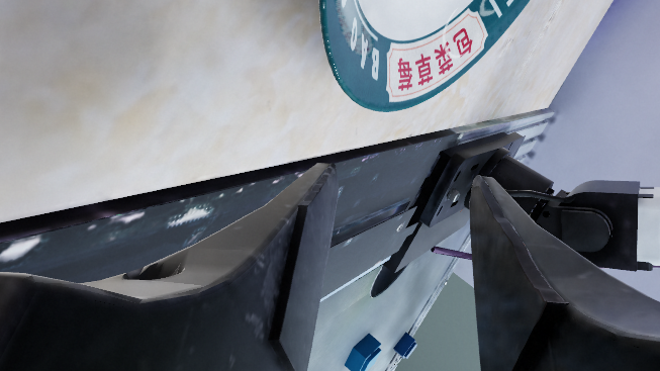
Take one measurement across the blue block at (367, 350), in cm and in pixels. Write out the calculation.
True span ~ 4.5 cm
Opposite edges: (349, 369), (378, 340)
Apparent span = sqrt((378 - 349)**2 + (369 - 340)**2) = 41 px
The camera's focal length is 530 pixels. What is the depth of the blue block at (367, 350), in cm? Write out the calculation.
Depth = focal length * true span / apparent span = 530 * 4.5 / 41 = 58.2 cm
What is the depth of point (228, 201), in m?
0.219
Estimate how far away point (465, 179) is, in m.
0.459
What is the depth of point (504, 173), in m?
0.481
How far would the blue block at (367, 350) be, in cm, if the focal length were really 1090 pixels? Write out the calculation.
Depth = focal length * true span / apparent span = 1090 * 4.5 / 41 = 119.6 cm
